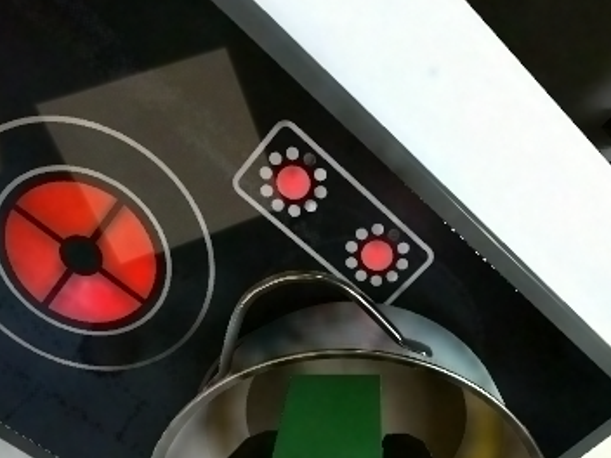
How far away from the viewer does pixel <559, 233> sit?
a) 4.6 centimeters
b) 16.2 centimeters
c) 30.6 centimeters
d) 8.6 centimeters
b
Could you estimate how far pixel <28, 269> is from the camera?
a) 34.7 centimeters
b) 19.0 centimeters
b
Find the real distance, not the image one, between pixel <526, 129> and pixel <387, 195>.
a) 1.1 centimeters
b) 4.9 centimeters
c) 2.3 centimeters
b
